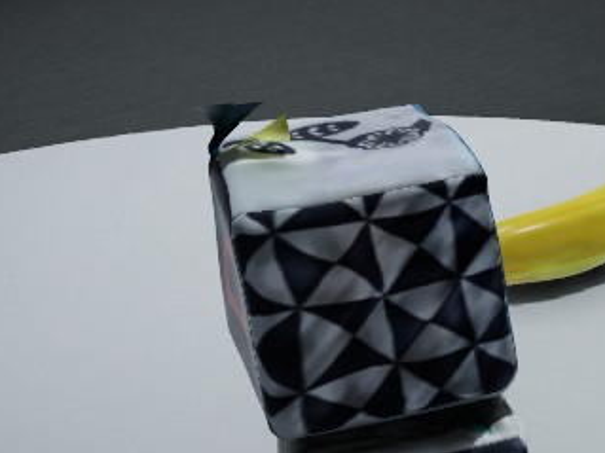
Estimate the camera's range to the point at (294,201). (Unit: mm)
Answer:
It's about 414 mm away.
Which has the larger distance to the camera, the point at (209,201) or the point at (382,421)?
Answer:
My answer is the point at (209,201).
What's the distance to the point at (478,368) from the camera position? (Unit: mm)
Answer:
About 437 mm.
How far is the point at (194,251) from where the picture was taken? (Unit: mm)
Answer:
Maybe 778 mm.
